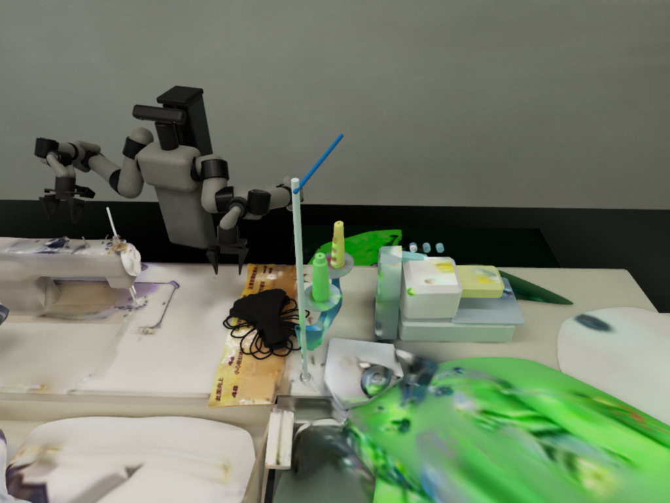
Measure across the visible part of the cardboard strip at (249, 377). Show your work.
Actual size ≈ 18.3 cm
Edges: (218, 368), (279, 386)
Apparent size = √((279 - 218)² + (386 - 368)²) = 64 px
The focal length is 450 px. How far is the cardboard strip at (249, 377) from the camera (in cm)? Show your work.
Distance = focal length · actual size / apparent size = 450 · 18.3 / 64 = 128.7 cm
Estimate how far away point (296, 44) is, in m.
2.530
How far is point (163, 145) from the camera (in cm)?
149.9
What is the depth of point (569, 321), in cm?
139.4
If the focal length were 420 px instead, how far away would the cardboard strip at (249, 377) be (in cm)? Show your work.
Distance = focal length · actual size / apparent size = 420 · 18.3 / 64 = 120.1 cm
